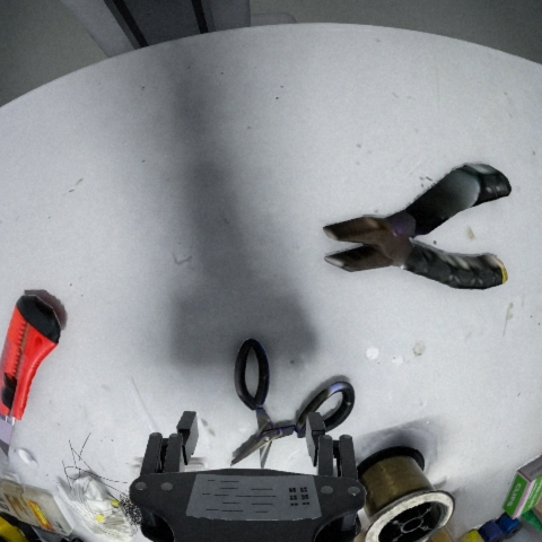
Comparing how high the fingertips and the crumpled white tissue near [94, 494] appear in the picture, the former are higher.
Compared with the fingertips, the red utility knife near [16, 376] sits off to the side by 0.20 m left.
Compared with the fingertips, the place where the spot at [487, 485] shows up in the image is lower.
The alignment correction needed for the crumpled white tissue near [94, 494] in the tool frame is 0.14 m left and 0.11 m down.
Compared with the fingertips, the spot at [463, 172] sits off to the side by 0.16 m right.
